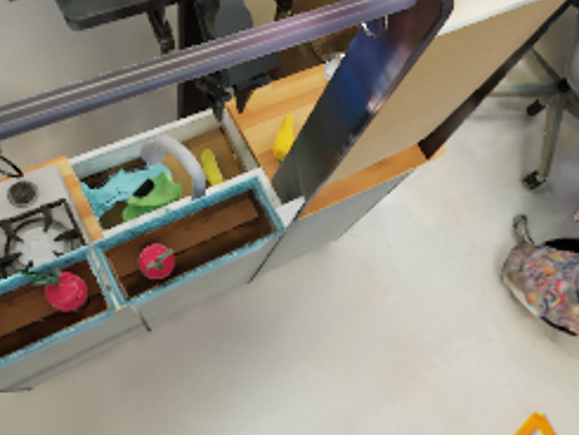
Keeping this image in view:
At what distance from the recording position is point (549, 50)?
6.756 feet

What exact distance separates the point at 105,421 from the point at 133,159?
2.441ft

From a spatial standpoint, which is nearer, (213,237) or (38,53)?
(213,237)

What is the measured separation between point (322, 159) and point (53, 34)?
4.349 ft

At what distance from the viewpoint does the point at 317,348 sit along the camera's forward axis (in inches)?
52.92

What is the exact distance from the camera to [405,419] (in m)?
1.333

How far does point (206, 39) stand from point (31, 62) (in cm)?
106.6

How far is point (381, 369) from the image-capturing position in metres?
1.371

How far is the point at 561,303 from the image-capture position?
146.9cm

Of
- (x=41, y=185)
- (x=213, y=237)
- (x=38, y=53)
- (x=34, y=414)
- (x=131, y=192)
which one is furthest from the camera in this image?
(x=38, y=53)

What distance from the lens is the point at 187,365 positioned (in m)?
1.230

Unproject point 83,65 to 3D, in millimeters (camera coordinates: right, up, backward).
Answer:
(-706, 510, -1493)

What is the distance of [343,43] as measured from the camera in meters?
1.740

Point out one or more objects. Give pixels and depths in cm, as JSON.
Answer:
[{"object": "planter", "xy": [211, 235], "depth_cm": 67.3}, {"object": "light blue cloth", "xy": [105, 192], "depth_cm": 80.3}, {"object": "gray faucet", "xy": [152, 154], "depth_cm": 65.8}]

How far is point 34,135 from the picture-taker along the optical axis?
1.362 metres

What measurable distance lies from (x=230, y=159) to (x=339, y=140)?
1.362ft

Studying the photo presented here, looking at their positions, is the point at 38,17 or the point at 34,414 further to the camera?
the point at 38,17

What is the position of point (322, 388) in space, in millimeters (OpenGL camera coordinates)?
(96, -529, -1303)
